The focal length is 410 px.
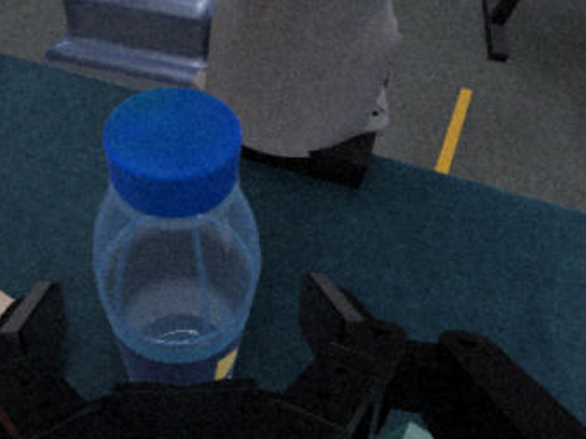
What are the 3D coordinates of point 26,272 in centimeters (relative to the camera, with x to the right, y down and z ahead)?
(-19.8, 3.8, 26.9)

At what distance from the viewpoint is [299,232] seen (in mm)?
349

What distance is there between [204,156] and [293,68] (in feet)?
0.80

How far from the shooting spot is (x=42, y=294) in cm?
11.3

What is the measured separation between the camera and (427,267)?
353mm

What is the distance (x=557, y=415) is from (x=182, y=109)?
0.11m

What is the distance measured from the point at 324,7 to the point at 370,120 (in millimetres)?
129

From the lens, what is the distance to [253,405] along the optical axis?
78 millimetres

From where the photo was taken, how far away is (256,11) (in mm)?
315

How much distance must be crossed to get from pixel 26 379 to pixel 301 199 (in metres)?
0.32

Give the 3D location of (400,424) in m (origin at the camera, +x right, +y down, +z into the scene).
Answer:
(0.063, 0.128, 0.264)

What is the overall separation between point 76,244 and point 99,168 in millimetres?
86

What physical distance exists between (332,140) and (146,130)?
0.29 metres

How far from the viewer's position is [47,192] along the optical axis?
1.051ft

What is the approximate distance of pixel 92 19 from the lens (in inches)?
20.86

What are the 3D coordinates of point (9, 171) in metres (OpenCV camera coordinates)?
(-0.250, -0.044, 0.326)

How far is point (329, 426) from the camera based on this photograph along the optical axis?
0.06 metres

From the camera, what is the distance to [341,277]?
12.93 inches
